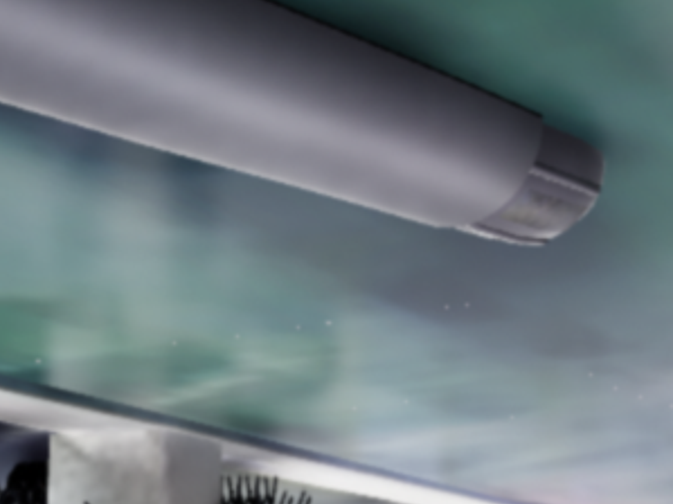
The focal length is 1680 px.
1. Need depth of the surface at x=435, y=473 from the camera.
approximately 91.6 cm
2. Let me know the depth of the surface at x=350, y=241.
approximately 43.8 cm
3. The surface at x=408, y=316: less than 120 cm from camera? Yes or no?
yes
